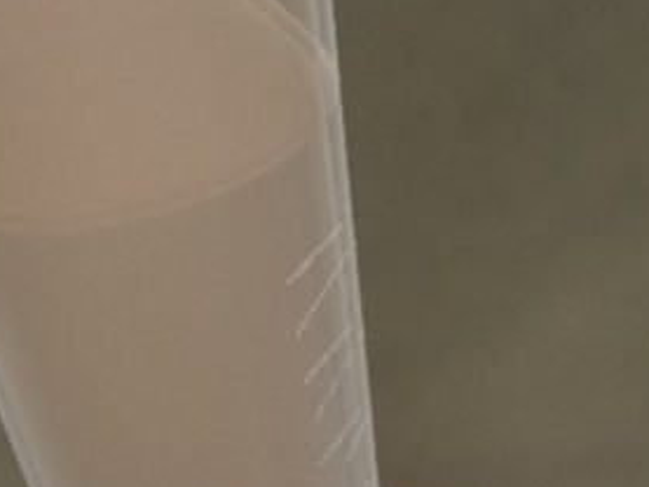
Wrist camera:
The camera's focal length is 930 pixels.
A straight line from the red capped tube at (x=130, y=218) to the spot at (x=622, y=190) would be 5.6 cm long.
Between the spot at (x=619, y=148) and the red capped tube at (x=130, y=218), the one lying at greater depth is the spot at (x=619, y=148).
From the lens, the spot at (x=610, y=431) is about 10.9 cm away.
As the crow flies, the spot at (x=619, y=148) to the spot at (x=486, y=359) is 2.6 cm.
